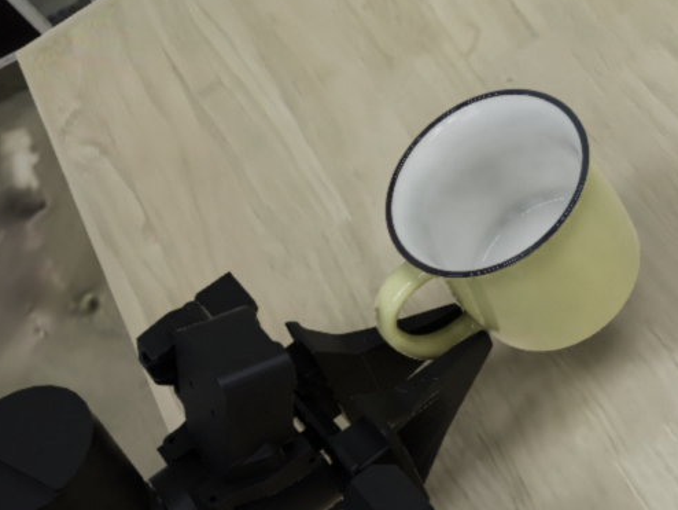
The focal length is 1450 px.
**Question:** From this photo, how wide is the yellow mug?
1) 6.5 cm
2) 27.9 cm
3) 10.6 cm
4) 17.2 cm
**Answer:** 3

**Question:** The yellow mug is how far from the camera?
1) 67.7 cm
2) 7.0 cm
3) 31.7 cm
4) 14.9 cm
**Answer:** 1

